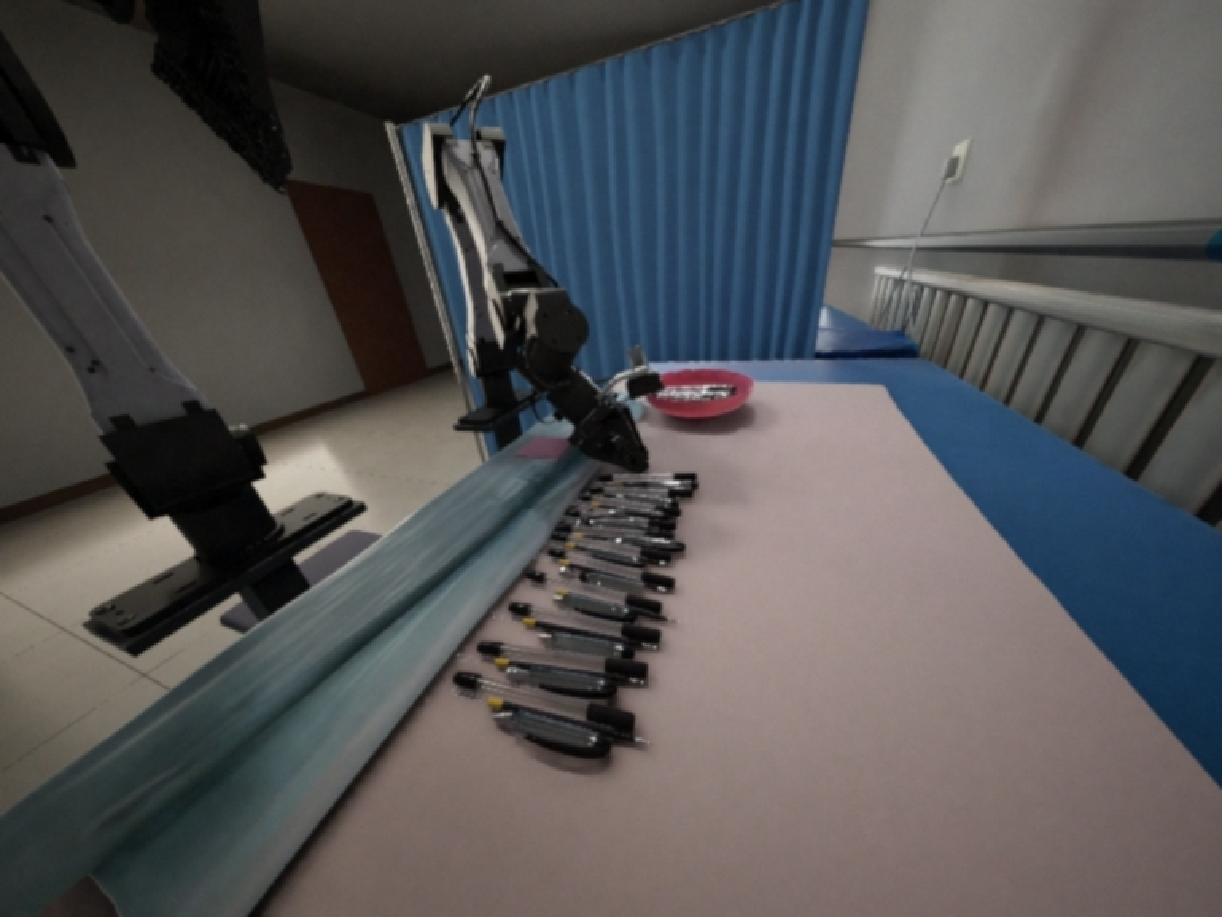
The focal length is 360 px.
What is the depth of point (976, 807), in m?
0.172
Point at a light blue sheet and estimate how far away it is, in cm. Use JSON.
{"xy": [255, 706], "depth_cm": 20.5}
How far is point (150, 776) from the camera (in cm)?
17.9
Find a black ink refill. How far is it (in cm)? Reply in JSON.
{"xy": [525, 664], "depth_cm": 25.2}
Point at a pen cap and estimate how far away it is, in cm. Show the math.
Position in the image: (572, 745)
Opposite edges: (512, 723), (610, 751)
Span in the image = sqrt((610 - 512)^2 + (751 - 723)^2) = 102 px
Physical span ≈ 5.9 cm
Depth = focal length * physical span / span in the image = 360 * 5.9 / 102 = 20.8 cm
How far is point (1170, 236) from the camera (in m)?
0.389
